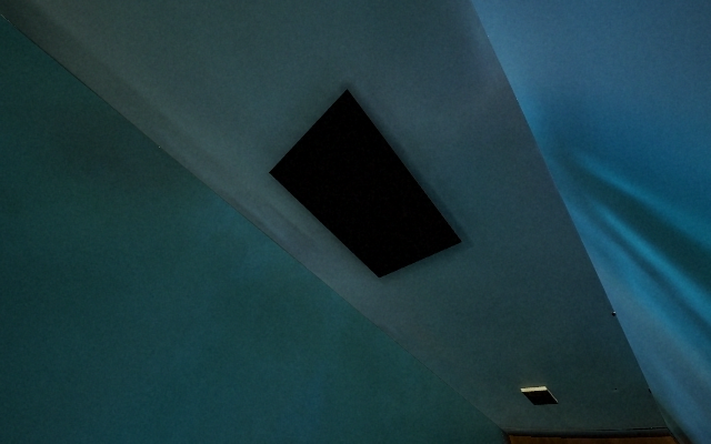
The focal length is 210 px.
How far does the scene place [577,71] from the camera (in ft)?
0.54

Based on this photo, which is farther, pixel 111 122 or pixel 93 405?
pixel 111 122

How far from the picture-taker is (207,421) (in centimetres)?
29.8

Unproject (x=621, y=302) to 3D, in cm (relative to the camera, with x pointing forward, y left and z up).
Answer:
(39.1, -48.7, -14.8)

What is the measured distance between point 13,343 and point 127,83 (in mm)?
394

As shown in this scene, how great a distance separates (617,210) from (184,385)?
1.878 feet

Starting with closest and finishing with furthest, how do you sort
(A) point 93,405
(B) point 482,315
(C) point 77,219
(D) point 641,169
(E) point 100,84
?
(D) point 641,169 → (A) point 93,405 → (C) point 77,219 → (E) point 100,84 → (B) point 482,315

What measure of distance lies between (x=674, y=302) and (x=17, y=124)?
33.19 inches

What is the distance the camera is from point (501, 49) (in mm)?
250

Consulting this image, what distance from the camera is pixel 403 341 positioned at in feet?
2.27

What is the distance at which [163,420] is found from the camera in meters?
0.27

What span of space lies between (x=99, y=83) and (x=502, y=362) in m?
1.16

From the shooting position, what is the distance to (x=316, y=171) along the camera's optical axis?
39.4 centimetres

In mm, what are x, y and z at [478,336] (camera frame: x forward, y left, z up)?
(601, -346, -324)

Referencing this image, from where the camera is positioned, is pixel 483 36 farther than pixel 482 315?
No

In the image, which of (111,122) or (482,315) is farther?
(482,315)

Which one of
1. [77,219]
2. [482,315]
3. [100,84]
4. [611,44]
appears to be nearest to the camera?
[611,44]

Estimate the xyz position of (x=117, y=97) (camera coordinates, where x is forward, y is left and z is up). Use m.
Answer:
(0.386, 0.430, 0.226)

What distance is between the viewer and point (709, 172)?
4.66 inches

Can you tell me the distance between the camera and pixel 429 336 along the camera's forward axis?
646 millimetres

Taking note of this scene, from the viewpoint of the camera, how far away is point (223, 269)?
0.41 meters

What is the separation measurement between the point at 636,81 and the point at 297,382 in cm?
55.9

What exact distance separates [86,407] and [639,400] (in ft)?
4.22
